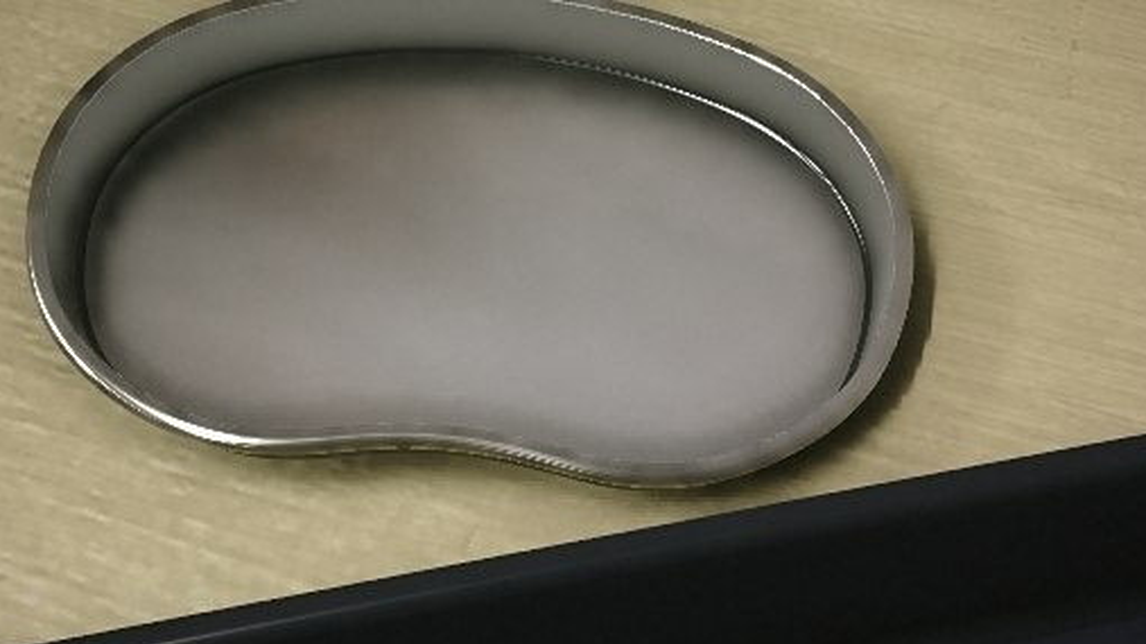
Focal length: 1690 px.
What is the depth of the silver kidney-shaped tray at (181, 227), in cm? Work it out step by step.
Actual size ≈ 19.9 cm
Edge pixels: (29, 193), (913, 270)
Size in pixels = √((913 − 29)² + (270 − 193)²) = 887 px
Distance from the camera = focal length × actual size / size in pixels = 1690 × 19.9 / 887 = 37.9 cm
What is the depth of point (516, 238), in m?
0.401
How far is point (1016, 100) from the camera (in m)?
0.432
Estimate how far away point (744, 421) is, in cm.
38.6
